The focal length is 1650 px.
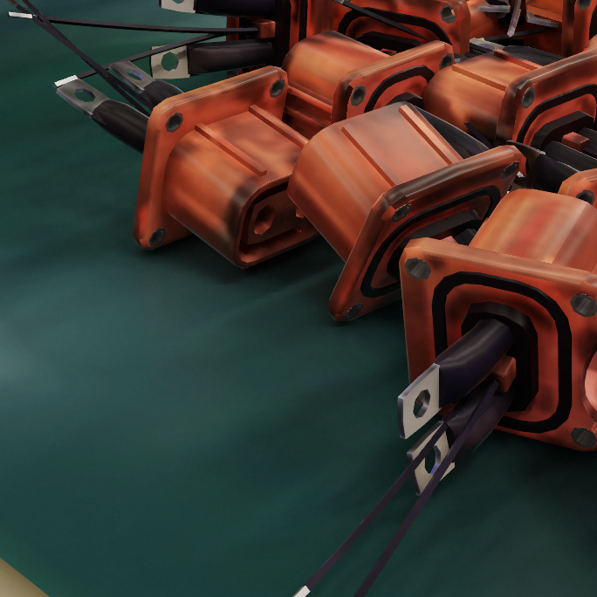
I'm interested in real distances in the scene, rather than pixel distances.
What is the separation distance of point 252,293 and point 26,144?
10.4cm

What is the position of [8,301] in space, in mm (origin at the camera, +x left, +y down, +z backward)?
(62, 1, -350)

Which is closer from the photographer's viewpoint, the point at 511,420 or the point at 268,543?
the point at 268,543

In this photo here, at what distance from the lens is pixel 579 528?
27.7 centimetres

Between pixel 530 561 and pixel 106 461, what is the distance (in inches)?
3.09

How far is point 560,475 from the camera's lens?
0.955ft

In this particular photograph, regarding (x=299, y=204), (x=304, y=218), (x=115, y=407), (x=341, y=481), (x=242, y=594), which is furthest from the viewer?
(x=304, y=218)

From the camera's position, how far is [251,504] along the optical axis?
28.4 centimetres

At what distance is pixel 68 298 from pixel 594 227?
118 millimetres

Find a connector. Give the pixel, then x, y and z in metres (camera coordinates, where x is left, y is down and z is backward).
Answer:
(501, 290), at (-0.035, -0.001, -0.280)

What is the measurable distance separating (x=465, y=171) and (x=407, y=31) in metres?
0.105

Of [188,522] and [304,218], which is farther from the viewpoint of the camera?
[304,218]

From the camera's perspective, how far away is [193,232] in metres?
0.360

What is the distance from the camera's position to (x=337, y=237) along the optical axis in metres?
0.334

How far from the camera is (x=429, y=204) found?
12.72 inches

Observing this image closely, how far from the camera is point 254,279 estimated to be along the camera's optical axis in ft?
1.178

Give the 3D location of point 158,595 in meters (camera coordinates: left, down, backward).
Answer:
(0.022, 0.047, -0.262)

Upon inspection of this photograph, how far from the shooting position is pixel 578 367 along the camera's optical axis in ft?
0.929
